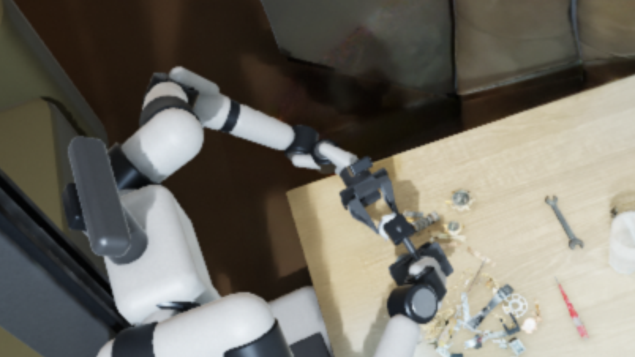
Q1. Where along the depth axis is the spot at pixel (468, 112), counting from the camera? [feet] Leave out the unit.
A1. 7.3

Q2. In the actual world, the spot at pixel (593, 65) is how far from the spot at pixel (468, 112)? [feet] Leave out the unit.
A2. 1.2

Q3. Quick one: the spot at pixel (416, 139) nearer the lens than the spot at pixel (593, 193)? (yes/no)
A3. no

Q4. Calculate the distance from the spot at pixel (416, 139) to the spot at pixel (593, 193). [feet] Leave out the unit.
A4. 2.5

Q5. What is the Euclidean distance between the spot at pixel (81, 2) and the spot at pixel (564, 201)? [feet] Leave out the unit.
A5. 6.4

